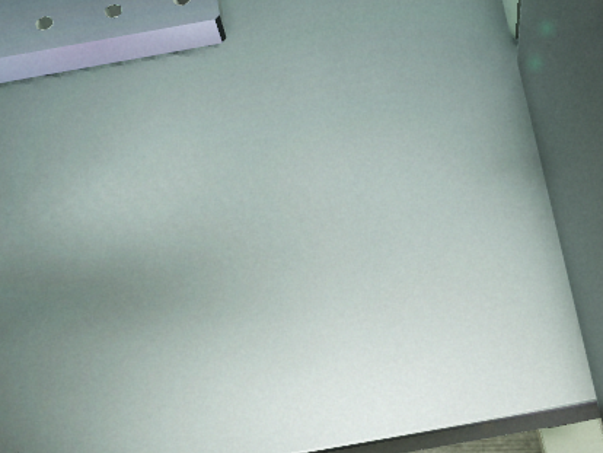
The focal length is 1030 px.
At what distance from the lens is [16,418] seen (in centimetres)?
33.0

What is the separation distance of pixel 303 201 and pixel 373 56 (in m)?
0.067

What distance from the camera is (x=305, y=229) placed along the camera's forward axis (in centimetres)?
35.3

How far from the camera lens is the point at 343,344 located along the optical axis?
1.078 ft

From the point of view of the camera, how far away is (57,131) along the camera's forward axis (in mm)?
389

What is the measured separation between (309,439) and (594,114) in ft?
0.426

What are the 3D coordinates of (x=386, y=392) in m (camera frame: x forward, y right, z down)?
(0.318, 0.027, 0.052)

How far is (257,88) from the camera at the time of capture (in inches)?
15.27

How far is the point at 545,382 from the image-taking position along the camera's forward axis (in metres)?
0.312

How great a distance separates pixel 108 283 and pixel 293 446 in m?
0.088

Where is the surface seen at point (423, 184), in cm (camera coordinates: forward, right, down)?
(35.7, 4.2, -1.4)

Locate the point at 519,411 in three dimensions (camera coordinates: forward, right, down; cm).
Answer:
(30.8, 6.7, 5.7)

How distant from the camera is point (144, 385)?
33.0 centimetres

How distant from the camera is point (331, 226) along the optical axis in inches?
13.88

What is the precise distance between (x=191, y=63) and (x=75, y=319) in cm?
11.0

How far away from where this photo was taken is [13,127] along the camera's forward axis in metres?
0.393

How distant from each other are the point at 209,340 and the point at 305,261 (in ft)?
0.136
